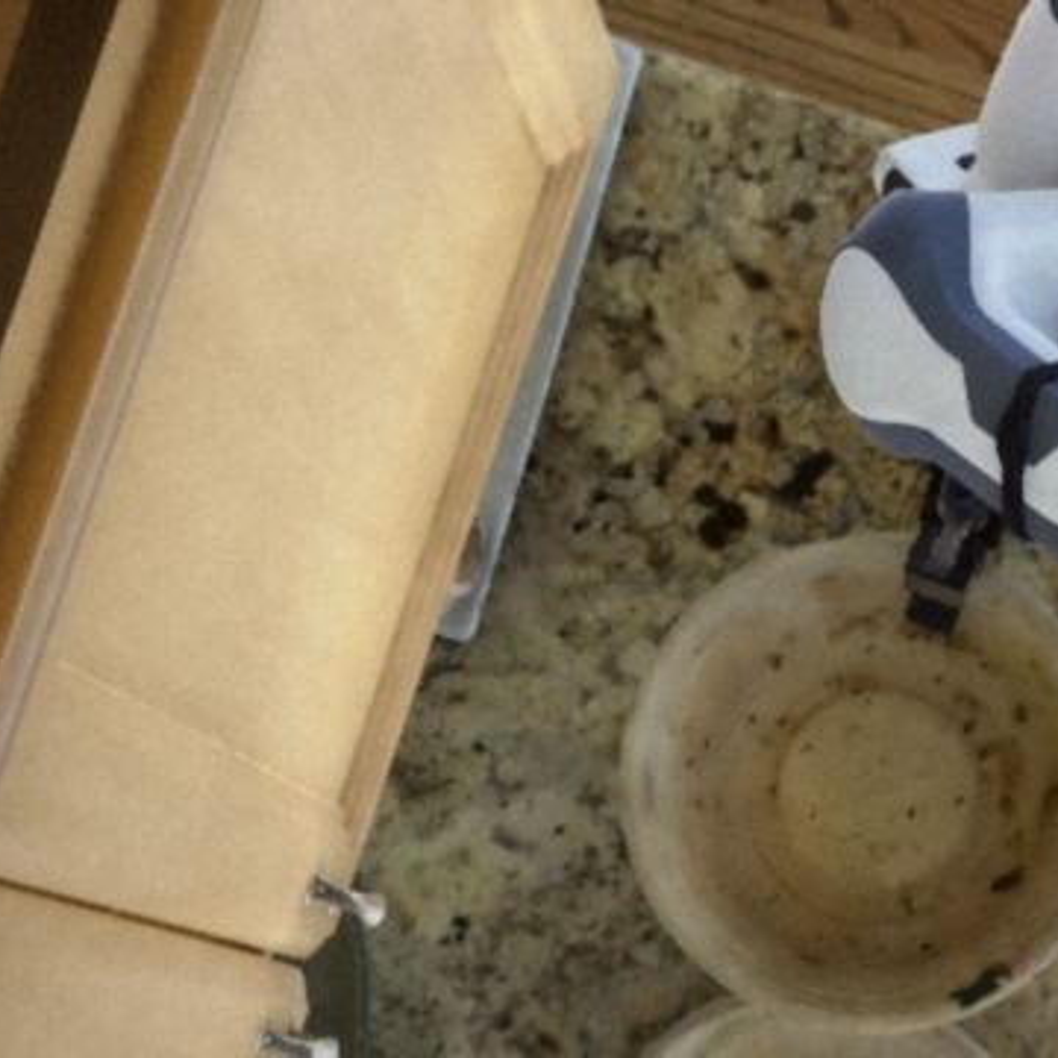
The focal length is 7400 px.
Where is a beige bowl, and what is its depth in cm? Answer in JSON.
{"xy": [871, 897], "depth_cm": 308.4}
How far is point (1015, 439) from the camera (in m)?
2.663
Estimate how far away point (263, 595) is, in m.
2.209
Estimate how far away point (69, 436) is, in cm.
173.0
